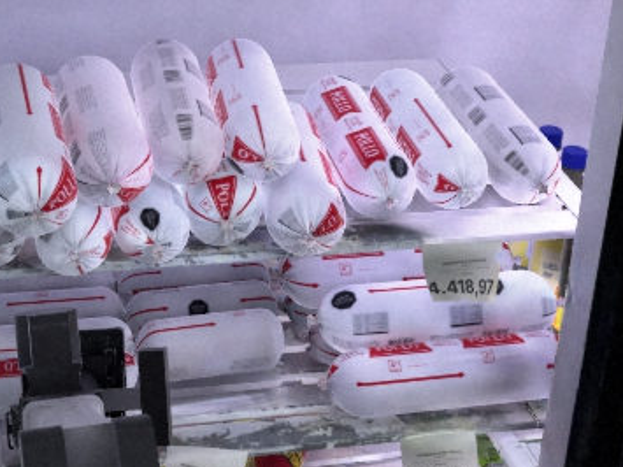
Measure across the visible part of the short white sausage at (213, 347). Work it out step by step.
Physical size ~ 6.9 cm
Edge pixels: (210, 314), (217, 375)
Size in the image = sqrt((217 - 210)**2 + (375 - 314)**2) = 61 px
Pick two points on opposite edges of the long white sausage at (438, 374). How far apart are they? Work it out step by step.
Physical size ~ 7.3 cm
Edge pixels: (435, 340), (442, 408)
Size in the image = sqrt((442 - 435)**2 + (408 - 340)**2) = 68 px
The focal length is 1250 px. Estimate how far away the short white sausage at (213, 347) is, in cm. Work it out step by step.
Depth = focal length * physical size / size in the image = 1250 * 6.9 / 61 = 141.4 cm
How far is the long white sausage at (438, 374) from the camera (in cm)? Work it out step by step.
Depth = focal length * physical size / size in the image = 1250 * 7.3 / 68 = 134.2 cm
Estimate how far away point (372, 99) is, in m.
1.423
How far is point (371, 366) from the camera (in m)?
1.324
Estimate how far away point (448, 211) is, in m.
1.288
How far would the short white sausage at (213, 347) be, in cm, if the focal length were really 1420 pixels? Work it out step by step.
Depth = focal length * physical size / size in the image = 1420 * 6.9 / 61 = 160.6 cm
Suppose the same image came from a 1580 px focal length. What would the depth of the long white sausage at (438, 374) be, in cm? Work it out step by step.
Depth = focal length * physical size / size in the image = 1580 * 7.3 / 68 = 169.6 cm
